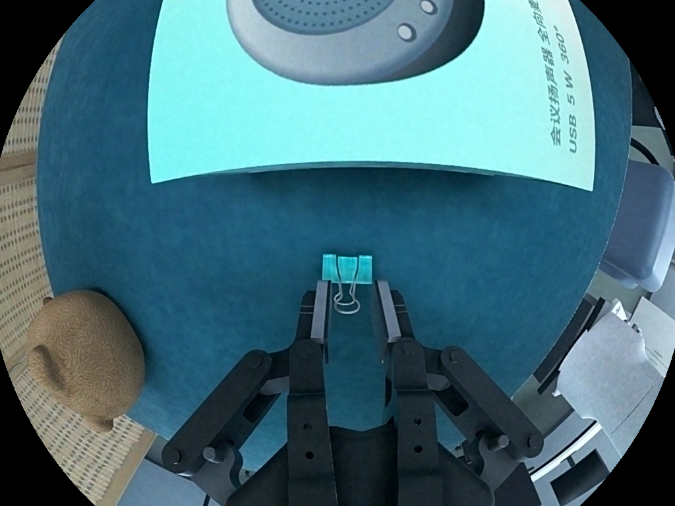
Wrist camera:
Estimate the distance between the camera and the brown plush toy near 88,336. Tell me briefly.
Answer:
4.8in, roughly.
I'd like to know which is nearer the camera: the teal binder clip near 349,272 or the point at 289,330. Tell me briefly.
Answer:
I'd say the teal binder clip near 349,272.
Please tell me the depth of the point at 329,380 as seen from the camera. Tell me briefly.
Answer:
The camera is 8.0in from the point at 329,380.
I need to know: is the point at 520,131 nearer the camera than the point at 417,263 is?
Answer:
yes
